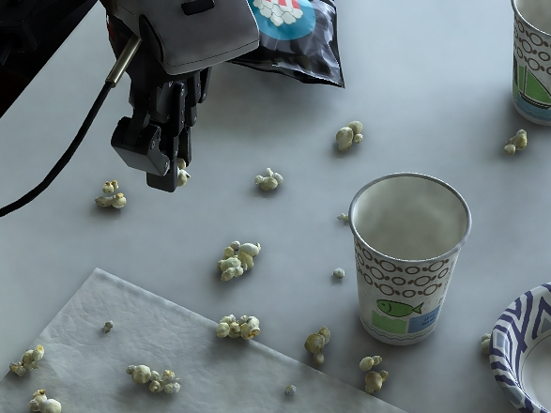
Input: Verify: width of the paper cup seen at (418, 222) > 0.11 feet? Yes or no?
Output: yes
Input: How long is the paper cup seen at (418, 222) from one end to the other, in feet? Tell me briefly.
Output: 0.4 feet end to end.
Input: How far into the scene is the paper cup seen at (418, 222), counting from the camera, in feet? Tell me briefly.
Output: 5.2 feet or so.
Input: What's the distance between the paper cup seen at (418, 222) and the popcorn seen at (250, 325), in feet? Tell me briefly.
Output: About 0.5 feet, straight-line.
